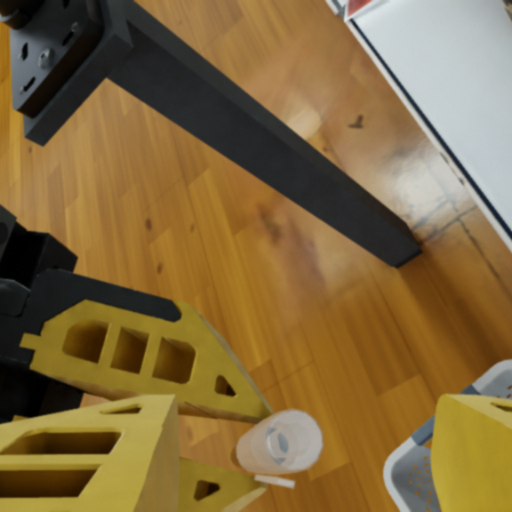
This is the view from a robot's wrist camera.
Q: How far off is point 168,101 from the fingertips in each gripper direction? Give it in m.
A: 0.057 m to the left, then 0.023 m up, then 0.360 m forward
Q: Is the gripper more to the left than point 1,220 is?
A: no
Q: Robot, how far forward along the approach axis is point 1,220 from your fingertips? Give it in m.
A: 0.087 m
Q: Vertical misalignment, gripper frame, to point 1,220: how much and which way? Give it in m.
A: 0.008 m up
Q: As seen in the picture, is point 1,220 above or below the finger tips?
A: above
